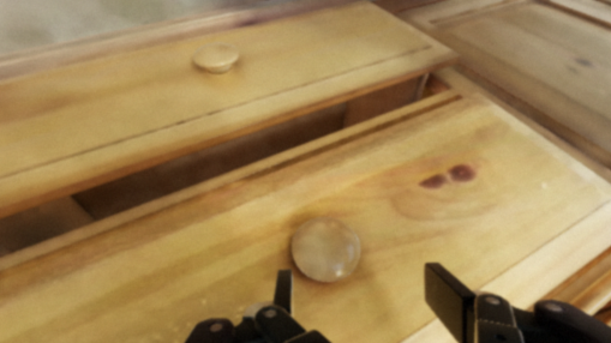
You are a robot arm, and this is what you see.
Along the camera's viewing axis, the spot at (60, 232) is 36.7 cm out.
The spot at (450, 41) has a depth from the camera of 45.9 cm.
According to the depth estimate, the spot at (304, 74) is 32.1 cm from the camera.
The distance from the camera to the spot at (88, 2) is 43.4 cm.
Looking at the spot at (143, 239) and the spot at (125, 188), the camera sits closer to the spot at (143, 239).
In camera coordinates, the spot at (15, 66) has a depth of 38.0 cm.
